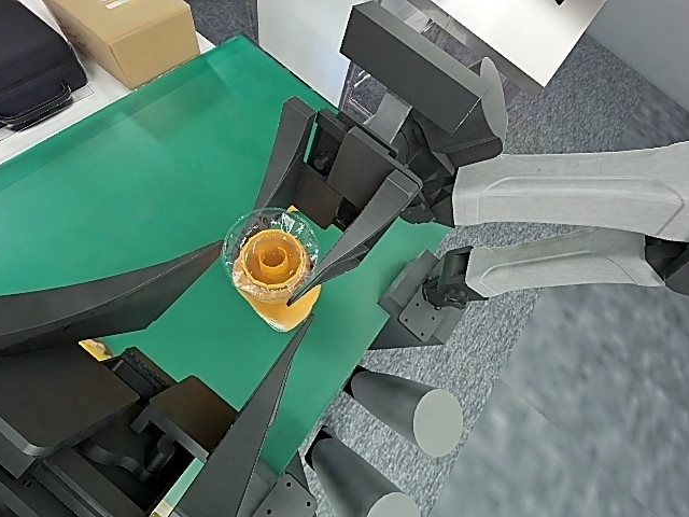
range to the surface at (615,178) ... 23.3cm.
range to the surface at (468,144) ... 23.7cm.
range to the surface at (315,289) ... 25.5cm.
range to the surface at (184,11) ... 65.6cm.
